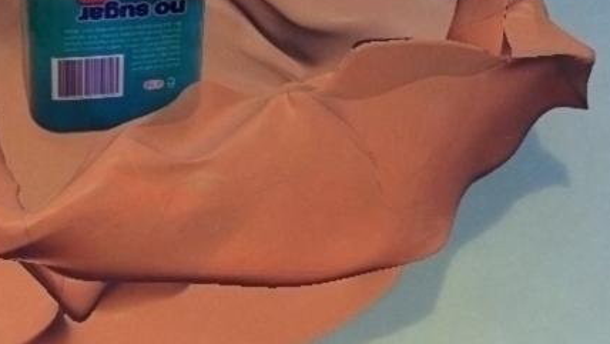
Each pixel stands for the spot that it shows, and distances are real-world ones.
From point (466,313) to point (361,339) it is 3.7 centimeters.
Point (435,307) lies at roughly 69.7 centimeters from the camera.
Point (361,339) is at a depth of 68.5 centimeters.
From the lens, point (587,132) is about 75.8 centimeters away.
